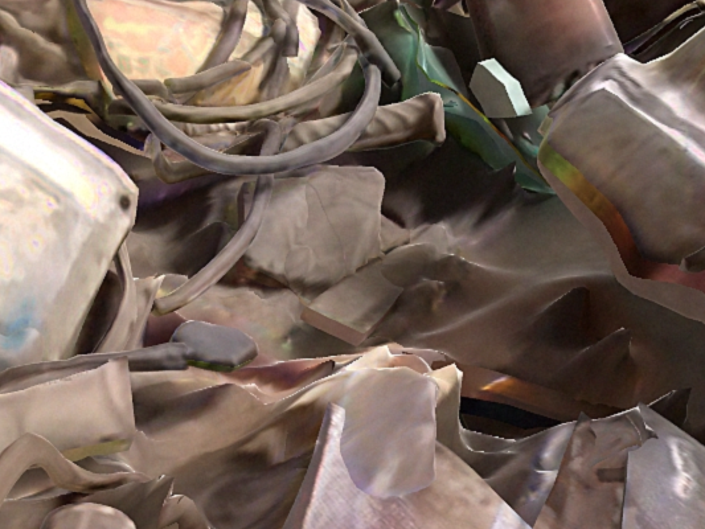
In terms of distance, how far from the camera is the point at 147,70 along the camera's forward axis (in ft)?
1.705

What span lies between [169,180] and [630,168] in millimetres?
240

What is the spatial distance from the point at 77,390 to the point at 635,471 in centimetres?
20.3

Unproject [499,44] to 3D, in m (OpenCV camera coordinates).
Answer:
(0.085, -0.130, 0.600)

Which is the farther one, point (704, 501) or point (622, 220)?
point (622, 220)

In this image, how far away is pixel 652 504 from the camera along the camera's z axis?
12.78 inches

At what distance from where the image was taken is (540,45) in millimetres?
587

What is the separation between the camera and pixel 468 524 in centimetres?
33.0

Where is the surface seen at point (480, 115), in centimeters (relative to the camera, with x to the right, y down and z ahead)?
(6.9, -8.1, 55.1)

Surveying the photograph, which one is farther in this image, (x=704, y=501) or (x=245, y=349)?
(x=245, y=349)

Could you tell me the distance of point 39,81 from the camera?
492mm

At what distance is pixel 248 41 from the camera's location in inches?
22.23

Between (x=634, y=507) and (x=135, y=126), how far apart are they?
311 millimetres

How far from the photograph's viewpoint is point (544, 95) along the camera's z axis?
0.596m

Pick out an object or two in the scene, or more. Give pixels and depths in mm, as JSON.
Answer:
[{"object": "pinkish-brown cylinder", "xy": [554, 36], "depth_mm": 585}, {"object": "tangled grey cables", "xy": [258, 121], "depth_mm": 550}, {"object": "grey-beige rectangular block", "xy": [102, 421], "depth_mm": 361}]

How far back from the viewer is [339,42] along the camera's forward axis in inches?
23.21

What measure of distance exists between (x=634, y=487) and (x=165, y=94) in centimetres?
29.6

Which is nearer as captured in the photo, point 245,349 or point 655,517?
point 655,517
